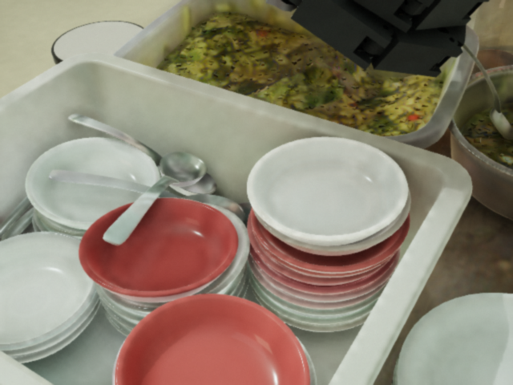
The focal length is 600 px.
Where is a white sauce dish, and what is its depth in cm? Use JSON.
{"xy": [304, 172], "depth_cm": 38.8}
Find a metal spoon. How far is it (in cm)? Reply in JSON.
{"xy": [506, 128], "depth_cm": 46.7}
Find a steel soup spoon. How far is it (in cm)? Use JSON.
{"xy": [175, 162], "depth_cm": 46.7}
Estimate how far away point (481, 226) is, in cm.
45.2
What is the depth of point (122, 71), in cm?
47.4
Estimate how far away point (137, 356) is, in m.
0.302
